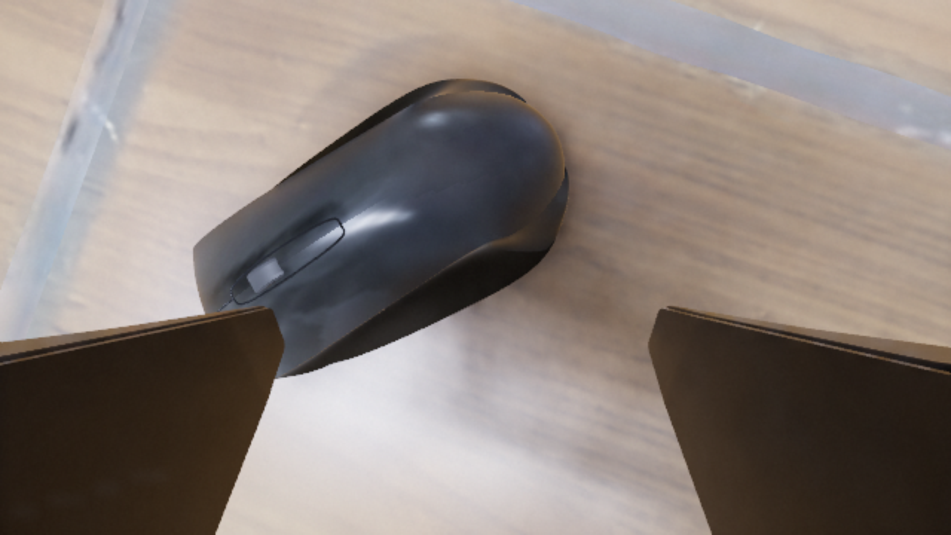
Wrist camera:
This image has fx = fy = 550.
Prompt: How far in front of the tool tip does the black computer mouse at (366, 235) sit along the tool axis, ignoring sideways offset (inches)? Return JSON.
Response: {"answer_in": 1.4}

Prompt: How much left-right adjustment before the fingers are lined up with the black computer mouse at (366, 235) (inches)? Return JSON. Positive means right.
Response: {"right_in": -1.0}

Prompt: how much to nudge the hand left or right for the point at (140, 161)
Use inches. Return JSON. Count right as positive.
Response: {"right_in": -4.3}

